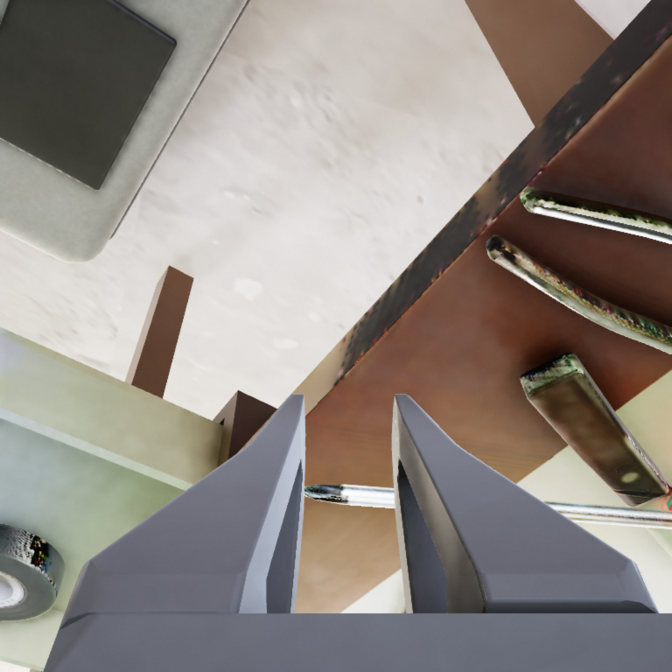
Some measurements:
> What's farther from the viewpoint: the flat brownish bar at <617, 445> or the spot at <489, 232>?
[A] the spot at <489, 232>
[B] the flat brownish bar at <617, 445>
[B] the flat brownish bar at <617, 445>
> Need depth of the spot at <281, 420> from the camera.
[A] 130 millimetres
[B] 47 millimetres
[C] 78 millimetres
[A] 130 millimetres
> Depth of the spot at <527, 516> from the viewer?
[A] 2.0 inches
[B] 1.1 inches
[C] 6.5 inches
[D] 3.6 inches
[D] 3.6 inches
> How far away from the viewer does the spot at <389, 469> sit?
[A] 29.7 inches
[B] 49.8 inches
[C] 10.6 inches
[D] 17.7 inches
[C] 10.6 inches
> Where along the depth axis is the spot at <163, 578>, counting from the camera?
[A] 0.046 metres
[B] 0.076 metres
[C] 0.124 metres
[B] 0.076 metres
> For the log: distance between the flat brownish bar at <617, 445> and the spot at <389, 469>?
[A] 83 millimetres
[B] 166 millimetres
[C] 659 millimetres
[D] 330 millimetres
[A] 83 millimetres
